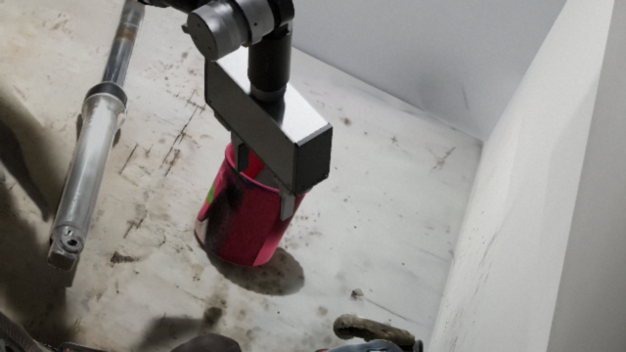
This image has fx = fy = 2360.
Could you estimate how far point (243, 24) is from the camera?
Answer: 2.19 m
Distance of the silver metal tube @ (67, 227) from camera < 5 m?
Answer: yes
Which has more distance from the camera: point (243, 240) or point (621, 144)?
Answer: point (243, 240)
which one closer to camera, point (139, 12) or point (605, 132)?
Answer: point (605, 132)
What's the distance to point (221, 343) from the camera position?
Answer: 2.46 m
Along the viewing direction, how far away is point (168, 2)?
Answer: 2.29 m
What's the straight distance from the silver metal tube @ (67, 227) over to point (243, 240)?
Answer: 0.23 m
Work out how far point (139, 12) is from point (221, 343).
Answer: 0.57 m
